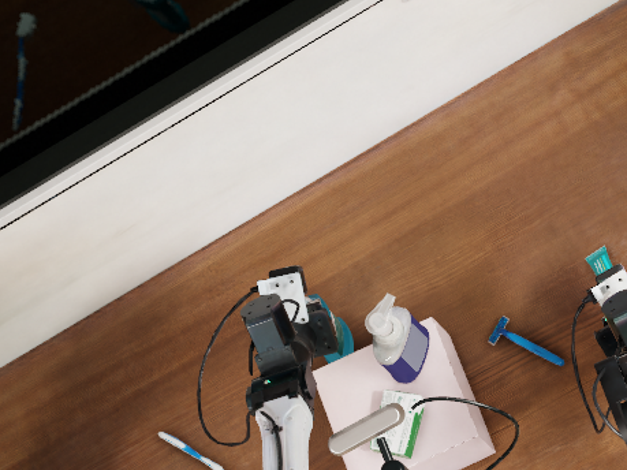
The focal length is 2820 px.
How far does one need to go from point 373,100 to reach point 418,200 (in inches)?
6.65

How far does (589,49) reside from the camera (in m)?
4.069

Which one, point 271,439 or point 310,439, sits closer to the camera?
point 271,439

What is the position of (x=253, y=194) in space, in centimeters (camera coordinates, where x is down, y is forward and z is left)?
(-5.8, 409.4, 8.7)

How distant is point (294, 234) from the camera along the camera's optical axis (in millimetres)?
4122

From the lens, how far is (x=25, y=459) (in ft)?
13.589

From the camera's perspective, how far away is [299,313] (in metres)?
3.801

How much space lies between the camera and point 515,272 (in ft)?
13.101

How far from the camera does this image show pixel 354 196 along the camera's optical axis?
13.487ft

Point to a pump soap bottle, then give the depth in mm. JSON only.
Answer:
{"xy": [415, 339], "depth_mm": 3839}

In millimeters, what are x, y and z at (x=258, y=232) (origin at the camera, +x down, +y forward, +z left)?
(-3, 4141, 80)

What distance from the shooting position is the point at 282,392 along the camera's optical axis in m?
3.656

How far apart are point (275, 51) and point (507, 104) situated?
44.2 centimetres

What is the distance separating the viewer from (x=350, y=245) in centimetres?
408.8

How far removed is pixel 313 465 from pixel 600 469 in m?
0.416

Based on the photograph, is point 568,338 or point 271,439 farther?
point 568,338

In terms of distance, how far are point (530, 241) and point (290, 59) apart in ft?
1.506
